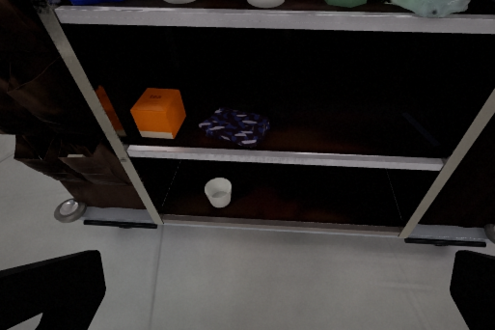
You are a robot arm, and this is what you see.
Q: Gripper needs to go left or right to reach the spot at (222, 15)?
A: left
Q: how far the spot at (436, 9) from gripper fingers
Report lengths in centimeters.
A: 44.4 centimeters
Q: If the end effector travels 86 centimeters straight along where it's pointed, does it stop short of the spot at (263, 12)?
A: nope
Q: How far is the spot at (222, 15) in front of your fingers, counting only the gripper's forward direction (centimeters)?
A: 38.0 centimeters
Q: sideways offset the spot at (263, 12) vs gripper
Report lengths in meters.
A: 0.014 meters to the left
